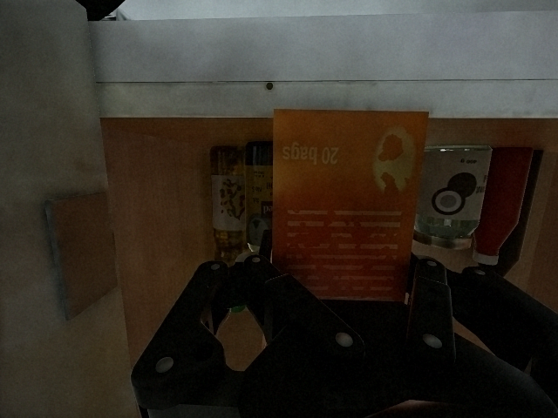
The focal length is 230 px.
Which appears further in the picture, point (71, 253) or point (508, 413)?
point (71, 253)

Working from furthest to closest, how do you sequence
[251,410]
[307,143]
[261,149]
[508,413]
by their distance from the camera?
[261,149] > [307,143] > [251,410] > [508,413]

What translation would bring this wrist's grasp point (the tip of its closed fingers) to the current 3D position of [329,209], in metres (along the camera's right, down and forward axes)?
(-0.007, -0.021, -0.054)

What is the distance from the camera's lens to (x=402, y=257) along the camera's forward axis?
120mm

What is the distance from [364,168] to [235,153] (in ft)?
0.888

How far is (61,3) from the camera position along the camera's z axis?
110 millimetres

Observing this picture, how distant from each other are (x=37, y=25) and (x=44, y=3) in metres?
0.012

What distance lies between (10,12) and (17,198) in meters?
0.071

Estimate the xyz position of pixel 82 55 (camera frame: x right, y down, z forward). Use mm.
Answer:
(-102, -80, 122)

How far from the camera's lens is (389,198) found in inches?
4.49

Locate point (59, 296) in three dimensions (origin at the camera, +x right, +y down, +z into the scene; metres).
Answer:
(-0.105, 0.042, 0.112)

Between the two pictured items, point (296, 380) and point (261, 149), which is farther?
point (261, 149)

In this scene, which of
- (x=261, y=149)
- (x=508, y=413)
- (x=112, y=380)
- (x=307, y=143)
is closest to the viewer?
(x=508, y=413)

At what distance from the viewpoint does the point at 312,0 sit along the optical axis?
1.262 feet

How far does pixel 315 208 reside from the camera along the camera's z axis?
11.5cm

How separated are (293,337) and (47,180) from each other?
125 millimetres

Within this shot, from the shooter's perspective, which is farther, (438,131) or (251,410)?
(438,131)

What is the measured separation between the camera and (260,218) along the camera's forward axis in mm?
283

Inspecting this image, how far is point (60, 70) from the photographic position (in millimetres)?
110

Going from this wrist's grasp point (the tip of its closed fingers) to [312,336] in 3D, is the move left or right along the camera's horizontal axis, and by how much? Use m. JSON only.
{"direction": "left", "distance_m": 0.022}

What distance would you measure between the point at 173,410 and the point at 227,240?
0.319 m

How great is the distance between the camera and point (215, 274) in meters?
0.104

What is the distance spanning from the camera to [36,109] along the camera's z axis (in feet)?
0.328

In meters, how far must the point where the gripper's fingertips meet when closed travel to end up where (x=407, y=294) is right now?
0.392

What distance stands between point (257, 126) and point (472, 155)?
273mm

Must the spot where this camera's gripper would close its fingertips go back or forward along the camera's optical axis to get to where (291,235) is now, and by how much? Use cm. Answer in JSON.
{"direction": "back", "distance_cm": 5.2}

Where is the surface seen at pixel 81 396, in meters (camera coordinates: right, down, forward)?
(-0.106, 0.100, 0.125)
